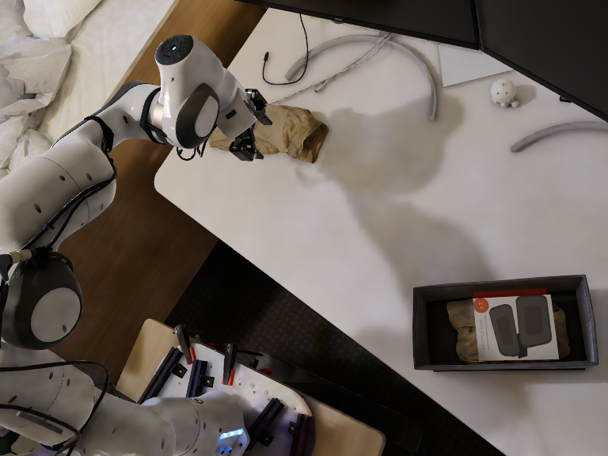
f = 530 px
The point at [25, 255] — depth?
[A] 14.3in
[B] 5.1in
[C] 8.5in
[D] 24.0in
D
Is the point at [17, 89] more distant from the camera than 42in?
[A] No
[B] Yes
B
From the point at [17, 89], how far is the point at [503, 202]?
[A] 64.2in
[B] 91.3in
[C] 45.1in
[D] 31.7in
A
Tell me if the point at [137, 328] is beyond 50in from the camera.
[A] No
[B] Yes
B
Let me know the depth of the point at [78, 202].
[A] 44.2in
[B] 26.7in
B
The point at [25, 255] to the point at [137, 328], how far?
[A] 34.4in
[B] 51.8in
B
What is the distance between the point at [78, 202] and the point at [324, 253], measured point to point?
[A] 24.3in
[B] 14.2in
A
